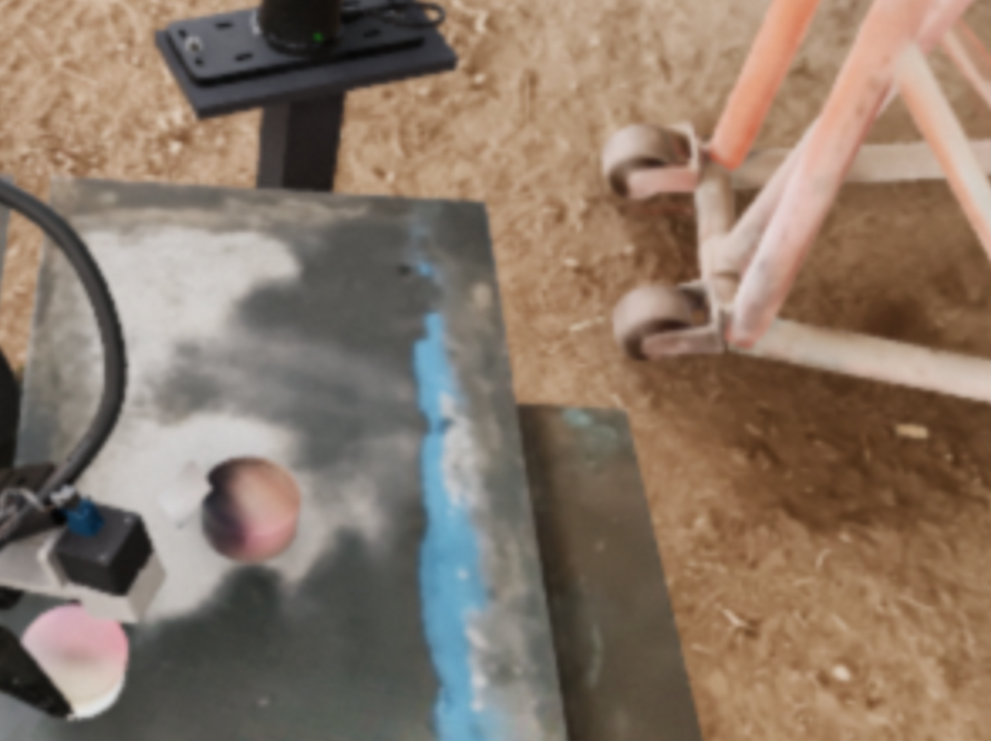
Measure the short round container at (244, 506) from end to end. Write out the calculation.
Real span ≈ 7.8 cm
Edges: (166, 508), (299, 508)
Apparent span = 299 - 166 = 133 px
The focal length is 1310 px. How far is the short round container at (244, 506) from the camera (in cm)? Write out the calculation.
Distance from the camera = focal length × real span / apparent span = 1310 × 7.8 / 133 = 76.8 cm
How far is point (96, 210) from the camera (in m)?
0.925
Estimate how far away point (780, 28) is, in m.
1.833
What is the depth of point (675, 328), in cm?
189.4
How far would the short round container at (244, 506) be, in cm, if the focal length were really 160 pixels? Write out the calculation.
Distance from the camera = focal length × real span / apparent span = 160 × 7.8 / 133 = 9.4 cm
